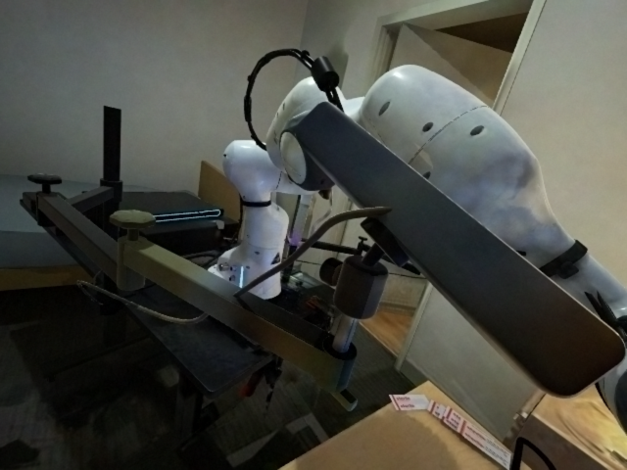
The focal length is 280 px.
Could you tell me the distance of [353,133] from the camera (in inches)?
5.99

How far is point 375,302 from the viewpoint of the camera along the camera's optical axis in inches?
6.19

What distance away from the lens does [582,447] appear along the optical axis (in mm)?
646

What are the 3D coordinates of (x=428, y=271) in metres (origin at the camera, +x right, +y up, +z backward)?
(0.048, -0.015, -0.118)

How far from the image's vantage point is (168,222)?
952 mm

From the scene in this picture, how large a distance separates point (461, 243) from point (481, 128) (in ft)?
0.568

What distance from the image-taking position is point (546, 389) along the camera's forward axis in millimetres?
93

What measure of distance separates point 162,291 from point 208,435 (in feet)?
2.662

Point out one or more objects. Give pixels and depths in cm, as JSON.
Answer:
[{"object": "flat sterile strip", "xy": [490, 446], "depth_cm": 53.9}]

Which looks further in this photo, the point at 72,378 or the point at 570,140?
the point at 72,378

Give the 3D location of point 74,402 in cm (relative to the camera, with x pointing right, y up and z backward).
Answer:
(-98.8, -69.6, -117.0)

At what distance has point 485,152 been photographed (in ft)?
0.754

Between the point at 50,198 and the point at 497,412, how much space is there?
71.18 inches

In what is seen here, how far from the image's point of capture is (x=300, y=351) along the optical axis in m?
0.182

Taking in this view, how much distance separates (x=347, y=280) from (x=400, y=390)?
1788 millimetres

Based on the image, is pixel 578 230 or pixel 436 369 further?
pixel 436 369

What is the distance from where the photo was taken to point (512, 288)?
103 mm

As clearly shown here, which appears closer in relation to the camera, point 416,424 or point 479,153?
point 479,153
